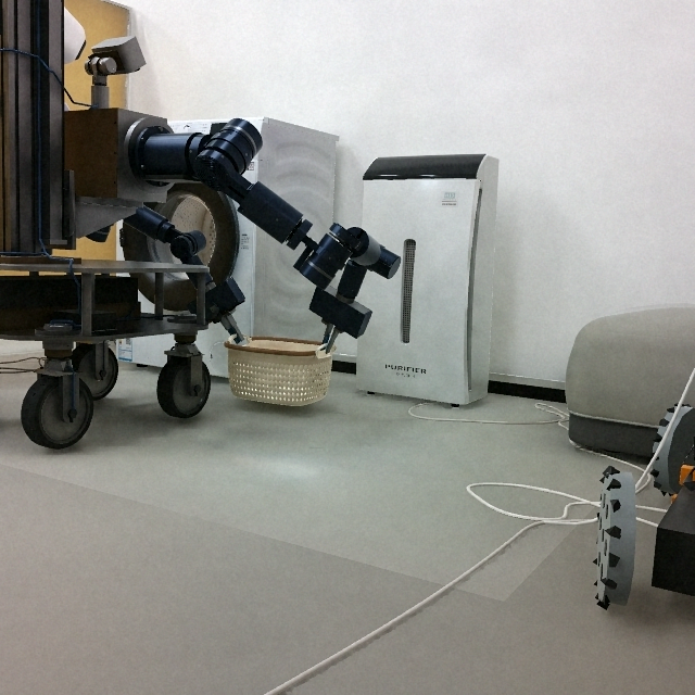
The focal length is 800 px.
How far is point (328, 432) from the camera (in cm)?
200.3
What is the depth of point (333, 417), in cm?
218.0
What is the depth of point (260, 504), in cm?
143.8
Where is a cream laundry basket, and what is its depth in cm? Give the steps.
Location: (281, 361)
Endpoints: (228, 365), (329, 376)
Size in pixels = sqrt((329 - 228)^2 + (376 - 365)^2) = 102 px
Physical size ≈ 28.4 cm
Depth = focal length * physical size / size in pixels = 800 * 28.4 / 102 = 222.7 cm
